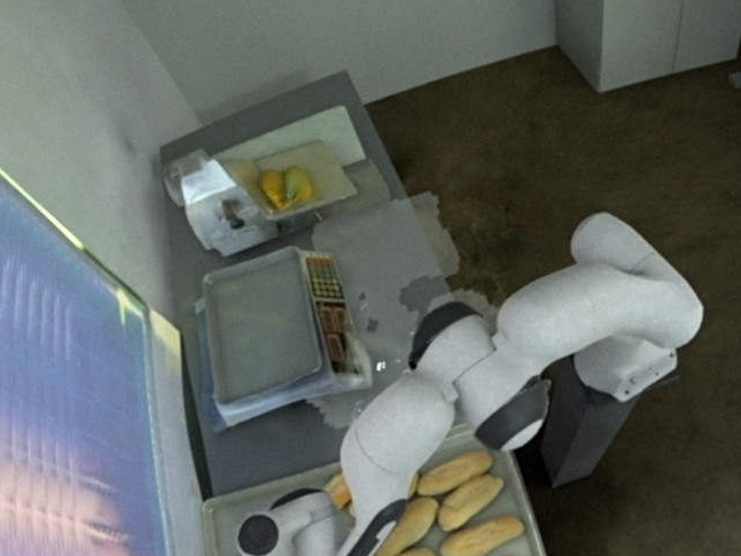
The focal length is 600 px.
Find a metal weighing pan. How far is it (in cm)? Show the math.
Pixel: (257, 330)
Endpoints: (207, 335), (311, 315)
Size in pixels = sqrt((311 - 207)^2 + (335 - 315)^2) = 106 px
Actual size ≈ 24.0 cm
Distance = focal length * actual size / size in pixels = 600 * 24.0 / 106 = 135.8 cm
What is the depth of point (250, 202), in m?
1.478
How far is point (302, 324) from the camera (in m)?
1.266
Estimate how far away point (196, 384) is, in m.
1.427
